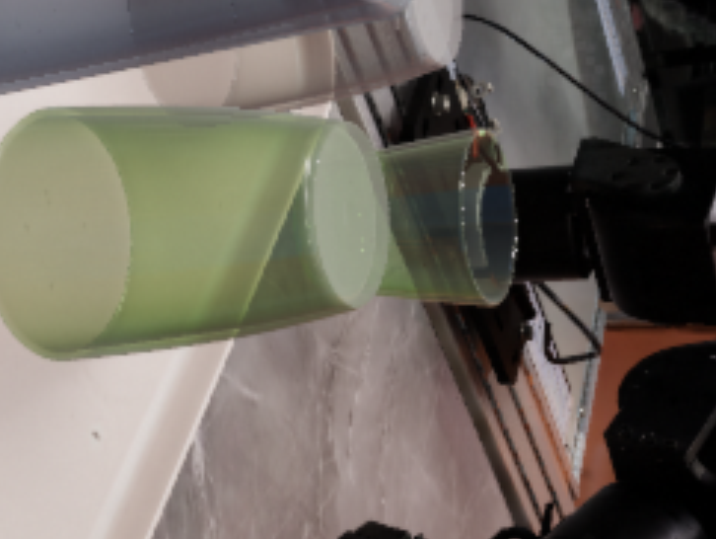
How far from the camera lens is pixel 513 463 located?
831 millimetres

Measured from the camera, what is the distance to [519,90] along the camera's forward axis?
0.89 metres

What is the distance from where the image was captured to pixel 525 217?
27.17 inches

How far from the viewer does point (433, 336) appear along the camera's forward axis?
711mm

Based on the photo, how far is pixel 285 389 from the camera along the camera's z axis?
543 mm

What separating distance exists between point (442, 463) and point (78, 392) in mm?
340

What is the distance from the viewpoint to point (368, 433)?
2.032 feet

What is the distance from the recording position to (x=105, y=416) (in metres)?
0.42

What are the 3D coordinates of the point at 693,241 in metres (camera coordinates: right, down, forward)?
(0.163, -0.014, 0.630)

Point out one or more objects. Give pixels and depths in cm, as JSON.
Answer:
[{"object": "green glass", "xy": [196, 270], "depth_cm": 34.7}]

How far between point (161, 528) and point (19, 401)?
95mm

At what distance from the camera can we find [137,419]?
43.5 cm

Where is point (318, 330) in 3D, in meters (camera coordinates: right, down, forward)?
(-0.017, 0.026, 0.574)
